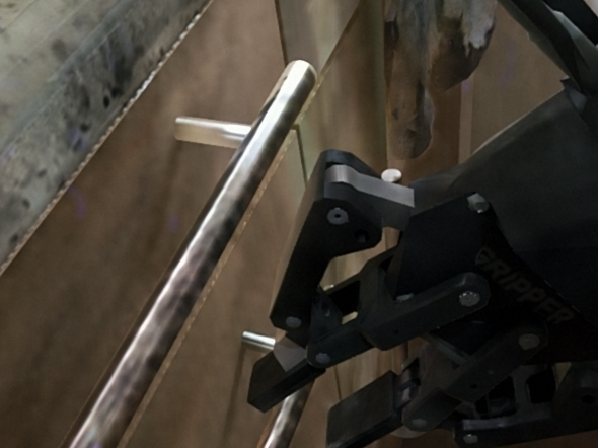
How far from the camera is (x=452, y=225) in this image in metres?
0.226

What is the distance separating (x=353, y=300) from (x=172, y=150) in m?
0.083

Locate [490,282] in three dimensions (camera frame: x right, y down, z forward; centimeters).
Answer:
(5.7, 1.7, 23.6)

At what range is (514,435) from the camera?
27.6cm

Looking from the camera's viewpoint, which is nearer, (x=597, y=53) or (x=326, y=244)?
(x=597, y=53)

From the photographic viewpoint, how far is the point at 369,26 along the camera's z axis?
0.458m

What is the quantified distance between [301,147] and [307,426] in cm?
19.3

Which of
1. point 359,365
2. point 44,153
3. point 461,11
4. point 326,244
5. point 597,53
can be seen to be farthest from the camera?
point 359,365

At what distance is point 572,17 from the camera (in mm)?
239

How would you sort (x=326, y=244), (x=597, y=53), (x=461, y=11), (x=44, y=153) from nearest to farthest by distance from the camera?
(x=44, y=153) → (x=597, y=53) → (x=326, y=244) → (x=461, y=11)

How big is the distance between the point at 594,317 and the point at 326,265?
0.075 metres

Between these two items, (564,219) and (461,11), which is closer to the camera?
(564,219)

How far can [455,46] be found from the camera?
0.463 metres

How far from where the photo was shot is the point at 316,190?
0.737ft

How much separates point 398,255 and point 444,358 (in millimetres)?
52

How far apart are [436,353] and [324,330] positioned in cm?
4.4

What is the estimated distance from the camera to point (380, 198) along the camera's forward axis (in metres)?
0.228

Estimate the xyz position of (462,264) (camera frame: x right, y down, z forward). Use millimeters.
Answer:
(49, 12, 233)

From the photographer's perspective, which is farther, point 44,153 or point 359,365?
point 359,365

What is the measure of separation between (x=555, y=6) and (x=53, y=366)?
187 millimetres

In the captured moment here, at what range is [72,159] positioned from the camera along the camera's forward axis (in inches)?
5.60

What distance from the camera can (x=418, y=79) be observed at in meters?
0.496

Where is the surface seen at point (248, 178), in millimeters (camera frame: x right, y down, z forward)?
(-15, -14, 231)
